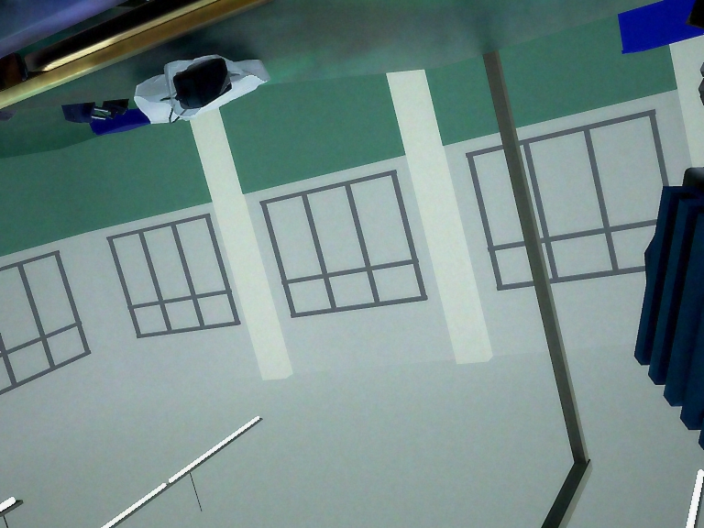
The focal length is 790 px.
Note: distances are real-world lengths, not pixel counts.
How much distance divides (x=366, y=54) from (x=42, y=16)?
0.573 metres

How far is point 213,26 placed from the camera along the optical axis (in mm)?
639

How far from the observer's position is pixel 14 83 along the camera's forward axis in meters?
0.759

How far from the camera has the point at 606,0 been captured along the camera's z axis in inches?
48.93

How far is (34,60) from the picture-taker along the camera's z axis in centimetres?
69.1

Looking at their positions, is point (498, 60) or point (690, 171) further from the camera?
point (498, 60)

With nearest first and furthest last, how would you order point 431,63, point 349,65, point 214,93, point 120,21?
point 120,21, point 214,93, point 349,65, point 431,63

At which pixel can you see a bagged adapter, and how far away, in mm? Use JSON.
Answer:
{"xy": [190, 84], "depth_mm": 730}

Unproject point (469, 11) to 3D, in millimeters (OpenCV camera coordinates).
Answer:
(143, -307, 955)

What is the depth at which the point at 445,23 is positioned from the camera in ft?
3.313

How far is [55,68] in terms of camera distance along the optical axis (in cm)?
70.9

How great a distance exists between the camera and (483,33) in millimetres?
1262

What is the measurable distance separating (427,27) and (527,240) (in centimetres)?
105.5

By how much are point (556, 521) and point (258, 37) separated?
1444 millimetres

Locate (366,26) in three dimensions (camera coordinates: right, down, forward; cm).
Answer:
(1.5, -25.9, 85.6)

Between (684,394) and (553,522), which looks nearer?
(684,394)

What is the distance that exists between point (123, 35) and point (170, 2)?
67mm

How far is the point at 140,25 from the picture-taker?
2.062 feet
